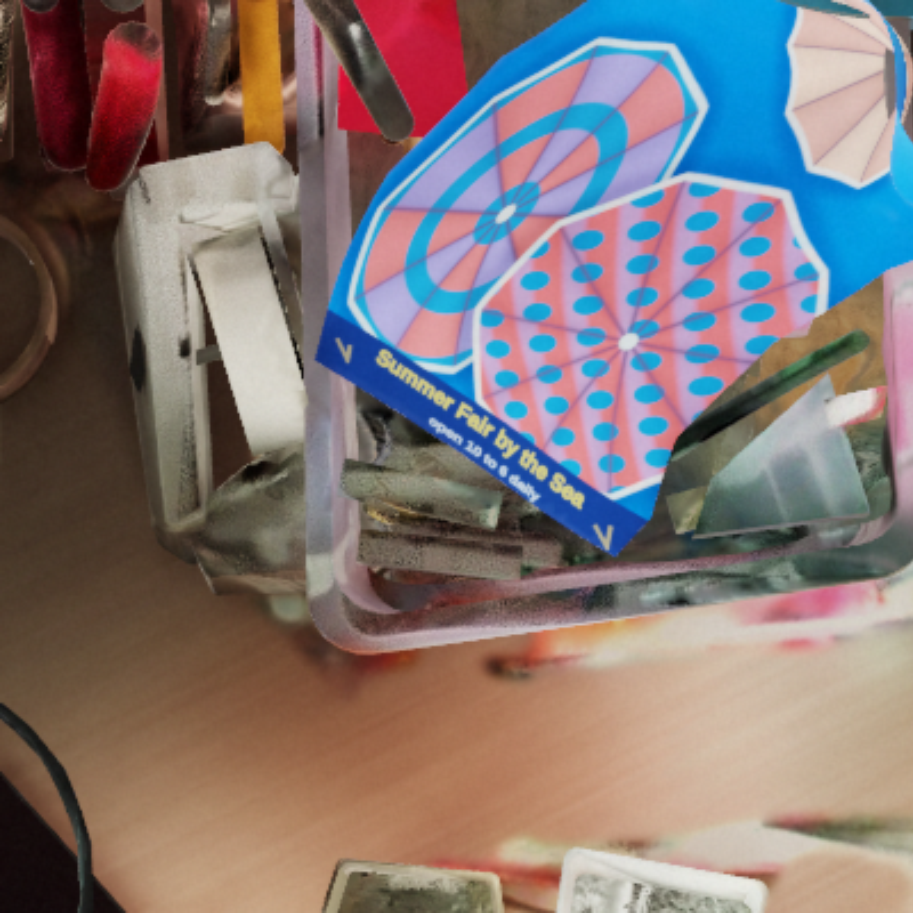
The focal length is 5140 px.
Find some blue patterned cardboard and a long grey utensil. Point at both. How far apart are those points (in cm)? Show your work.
Blue patterned cardboard: pixel (637, 245), depth: about 199.0 cm
Long grey utensil: pixel (354, 35), depth: about 196.5 cm
Offset in the image plane: about 13.4 cm
Depth offset = 199.0 - 196.5 = 2.5 cm
Distance = sqrt(offset in the image plane^2 + depth offset^2) = sqrt(13.4^2 + 2.5^2) = 13.6 cm
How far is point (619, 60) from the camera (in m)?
2.022
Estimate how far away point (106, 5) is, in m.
2.014
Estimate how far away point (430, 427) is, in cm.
198.2
